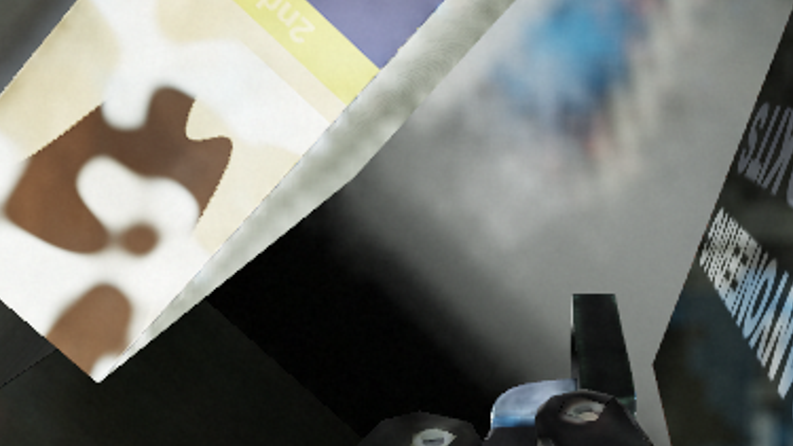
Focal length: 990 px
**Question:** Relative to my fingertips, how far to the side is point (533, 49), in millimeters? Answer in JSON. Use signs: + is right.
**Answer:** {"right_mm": -35}

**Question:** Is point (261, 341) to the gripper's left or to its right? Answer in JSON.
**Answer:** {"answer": "left"}

